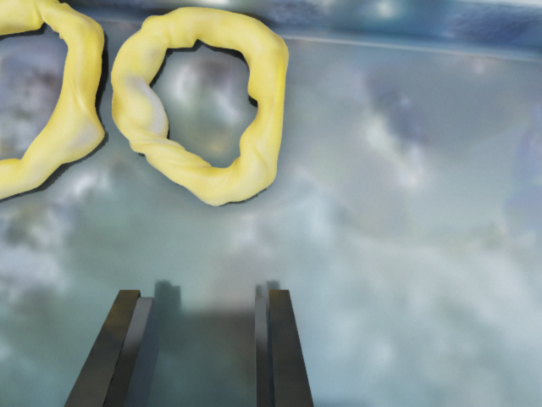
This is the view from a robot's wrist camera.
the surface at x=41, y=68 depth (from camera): 14.6 centimeters
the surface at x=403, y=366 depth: 13.9 centimeters
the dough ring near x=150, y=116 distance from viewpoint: 13.7 centimeters
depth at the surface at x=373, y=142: 14.6 centimeters
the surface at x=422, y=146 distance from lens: 14.6 centimeters
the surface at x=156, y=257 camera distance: 14.1 centimeters
